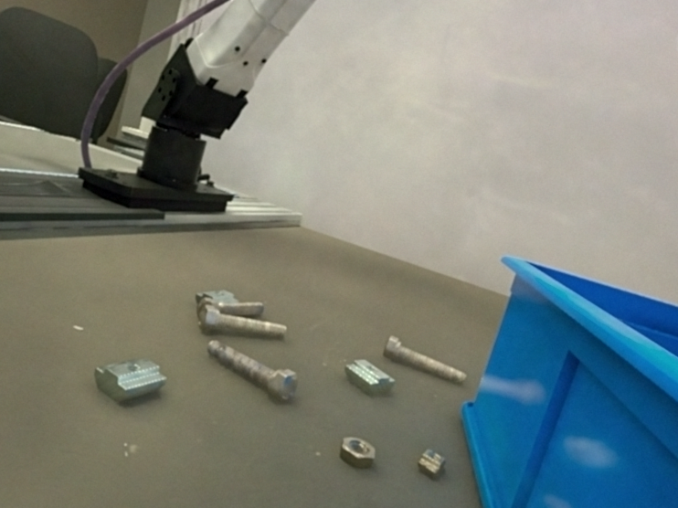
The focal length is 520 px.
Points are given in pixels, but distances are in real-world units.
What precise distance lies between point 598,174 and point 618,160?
0.096ft

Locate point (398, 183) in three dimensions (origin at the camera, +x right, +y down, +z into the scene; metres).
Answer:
(0.093, -0.113, 0.817)

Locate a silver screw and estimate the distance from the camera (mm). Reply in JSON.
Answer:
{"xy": [205, 323], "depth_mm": 274}

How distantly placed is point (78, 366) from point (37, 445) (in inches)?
2.09

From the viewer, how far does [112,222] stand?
0.46 meters

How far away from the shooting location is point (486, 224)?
2.555 ft

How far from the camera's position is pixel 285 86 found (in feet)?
2.85

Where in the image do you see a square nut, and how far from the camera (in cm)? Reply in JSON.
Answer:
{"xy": [361, 375], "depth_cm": 26.7}

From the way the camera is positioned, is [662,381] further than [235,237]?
No

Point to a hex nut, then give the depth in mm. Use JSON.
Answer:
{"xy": [355, 450], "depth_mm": 207}

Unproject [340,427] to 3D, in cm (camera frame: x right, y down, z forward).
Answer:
(0.0, 7.3, 22.4)

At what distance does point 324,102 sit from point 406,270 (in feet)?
1.13

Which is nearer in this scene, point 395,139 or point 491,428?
point 491,428

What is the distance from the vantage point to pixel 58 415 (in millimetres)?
173

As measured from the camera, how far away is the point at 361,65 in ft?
2.70

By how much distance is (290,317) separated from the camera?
34.7 cm

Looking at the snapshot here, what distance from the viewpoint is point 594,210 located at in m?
0.73

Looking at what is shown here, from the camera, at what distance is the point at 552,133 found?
74.0 cm

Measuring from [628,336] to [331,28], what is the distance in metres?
0.82

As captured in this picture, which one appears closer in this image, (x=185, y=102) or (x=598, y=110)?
(x=185, y=102)
